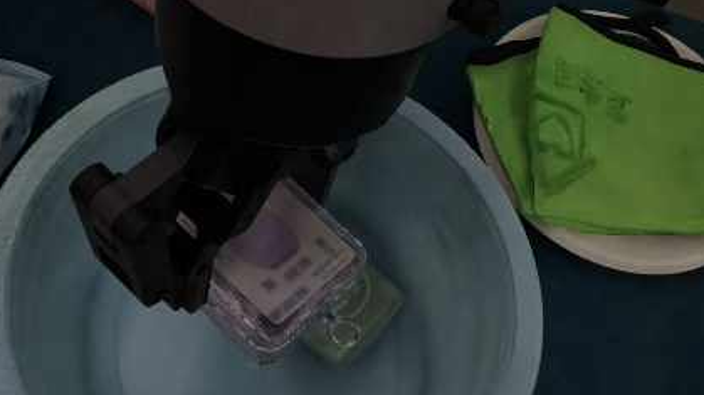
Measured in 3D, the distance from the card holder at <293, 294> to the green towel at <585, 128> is 11.7 in.
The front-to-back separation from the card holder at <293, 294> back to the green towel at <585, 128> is 9.0 in.
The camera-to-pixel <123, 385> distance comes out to 18.2 in.
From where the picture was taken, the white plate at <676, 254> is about 21.5 in away.
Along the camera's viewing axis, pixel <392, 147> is 19.1 in out.
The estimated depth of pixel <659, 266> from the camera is 21.1 in.
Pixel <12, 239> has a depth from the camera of 15.8 in.
